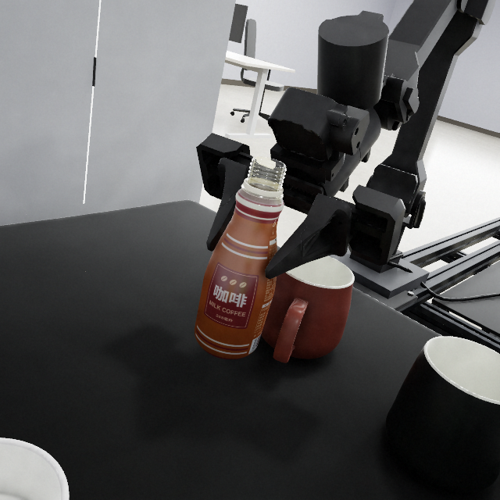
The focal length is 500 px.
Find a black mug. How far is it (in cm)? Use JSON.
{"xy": [420, 426], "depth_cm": 38.3}
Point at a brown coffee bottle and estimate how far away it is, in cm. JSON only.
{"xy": [241, 288], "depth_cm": 38.2}
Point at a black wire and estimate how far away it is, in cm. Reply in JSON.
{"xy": [438, 297], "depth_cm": 84.7}
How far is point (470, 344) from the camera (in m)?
0.43
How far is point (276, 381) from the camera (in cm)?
46.6
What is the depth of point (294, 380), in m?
0.47
